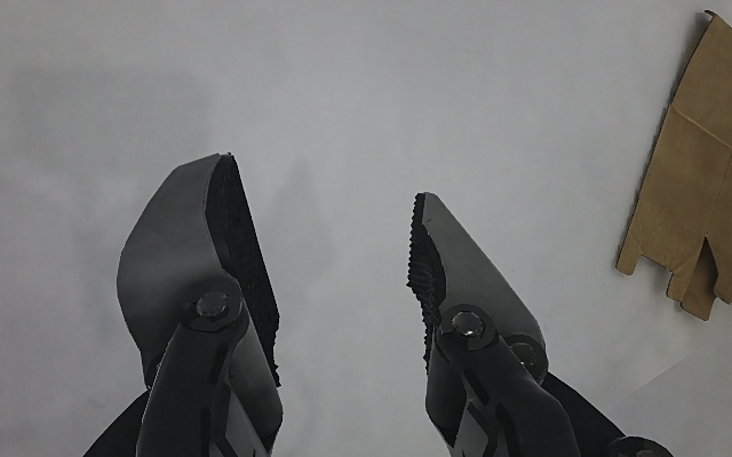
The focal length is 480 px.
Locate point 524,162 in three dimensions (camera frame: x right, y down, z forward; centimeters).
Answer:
(10.3, -4.3, 31.5)

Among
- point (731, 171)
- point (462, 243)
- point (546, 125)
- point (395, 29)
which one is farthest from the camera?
point (731, 171)

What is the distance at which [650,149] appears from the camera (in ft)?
1.248

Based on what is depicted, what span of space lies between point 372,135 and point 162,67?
0.106 m

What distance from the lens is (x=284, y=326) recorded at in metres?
0.243

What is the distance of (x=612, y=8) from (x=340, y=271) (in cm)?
27.5

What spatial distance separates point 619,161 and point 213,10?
0.302 m

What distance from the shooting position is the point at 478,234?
0.987 feet

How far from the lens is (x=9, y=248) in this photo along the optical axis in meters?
0.185

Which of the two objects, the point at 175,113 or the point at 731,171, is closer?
the point at 175,113

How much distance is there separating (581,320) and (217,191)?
0.337m

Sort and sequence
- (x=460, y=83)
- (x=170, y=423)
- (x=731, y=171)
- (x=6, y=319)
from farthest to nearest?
(x=731, y=171) > (x=460, y=83) > (x=6, y=319) > (x=170, y=423)

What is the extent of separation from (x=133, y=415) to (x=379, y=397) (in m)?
0.207

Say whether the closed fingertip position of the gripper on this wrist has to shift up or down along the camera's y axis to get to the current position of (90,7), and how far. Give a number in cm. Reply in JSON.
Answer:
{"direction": "up", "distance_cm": 8.2}

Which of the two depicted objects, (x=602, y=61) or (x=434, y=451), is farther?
(x=602, y=61)

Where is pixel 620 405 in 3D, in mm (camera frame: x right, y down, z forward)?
(879, 610, 1663)

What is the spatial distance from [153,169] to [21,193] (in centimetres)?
4.8

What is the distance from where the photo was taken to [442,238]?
0.348ft

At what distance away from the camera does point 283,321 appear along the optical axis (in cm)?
24.3

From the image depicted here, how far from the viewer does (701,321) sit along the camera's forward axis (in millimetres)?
443

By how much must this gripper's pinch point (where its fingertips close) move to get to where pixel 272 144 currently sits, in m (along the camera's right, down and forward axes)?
(-0.037, -0.034, 0.103)

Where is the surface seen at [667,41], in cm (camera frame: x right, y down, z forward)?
(23.7, -14.7, 37.9)

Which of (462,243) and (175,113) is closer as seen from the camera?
(462,243)

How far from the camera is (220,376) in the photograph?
0.072 metres

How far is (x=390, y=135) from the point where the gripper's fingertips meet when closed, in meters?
0.143

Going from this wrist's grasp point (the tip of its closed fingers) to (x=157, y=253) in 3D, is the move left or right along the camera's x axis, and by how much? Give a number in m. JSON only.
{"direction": "left", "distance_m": 0.027}

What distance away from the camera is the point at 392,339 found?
276mm
